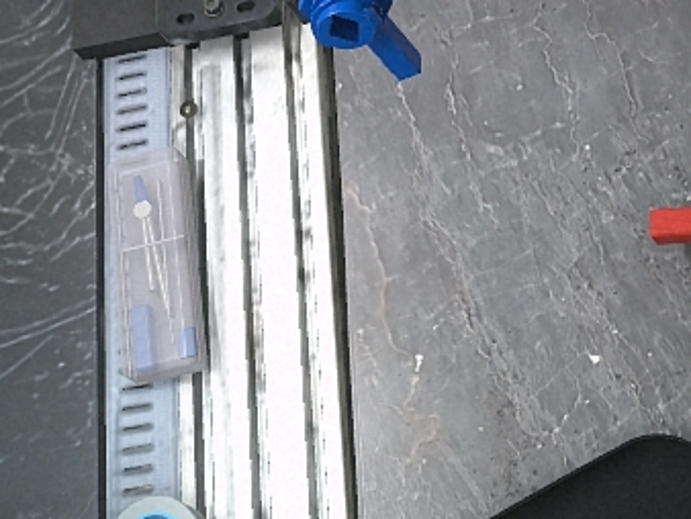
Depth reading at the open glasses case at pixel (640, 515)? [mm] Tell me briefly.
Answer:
Maybe 805 mm.
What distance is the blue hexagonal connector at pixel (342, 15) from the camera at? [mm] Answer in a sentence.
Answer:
It's roughly 565 mm from the lens.
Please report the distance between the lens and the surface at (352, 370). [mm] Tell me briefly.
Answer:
Maybe 877 mm.
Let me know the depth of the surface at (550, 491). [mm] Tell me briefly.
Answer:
About 810 mm from the camera.
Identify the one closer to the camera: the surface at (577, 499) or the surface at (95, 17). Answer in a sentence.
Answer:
The surface at (577, 499) is the nearer one.
